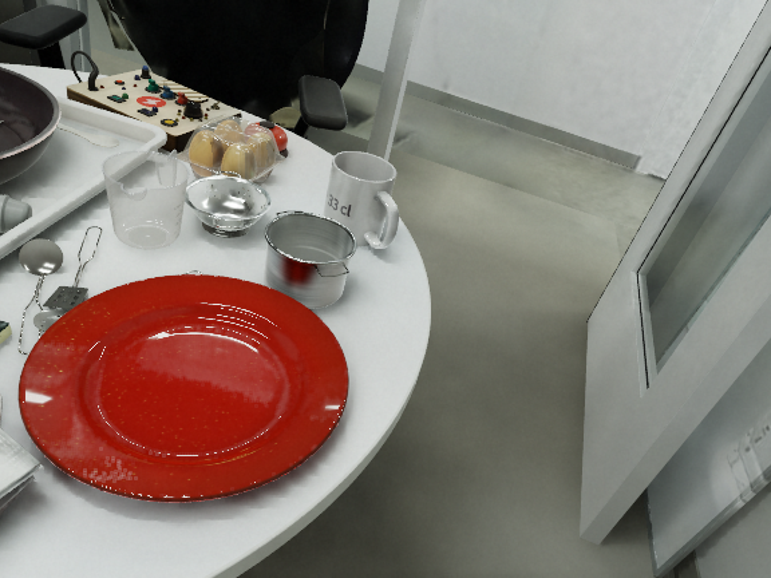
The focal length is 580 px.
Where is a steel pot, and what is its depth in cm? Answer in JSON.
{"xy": [313, 274], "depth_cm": 59.7}
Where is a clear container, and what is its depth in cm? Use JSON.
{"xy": [157, 175], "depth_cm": 65.0}
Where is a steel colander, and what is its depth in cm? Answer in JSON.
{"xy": [226, 194], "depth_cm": 72.7}
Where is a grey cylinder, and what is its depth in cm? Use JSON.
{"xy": [7, 212], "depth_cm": 57.3}
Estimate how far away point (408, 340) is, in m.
0.629
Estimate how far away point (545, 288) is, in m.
2.191
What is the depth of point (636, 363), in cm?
140.6
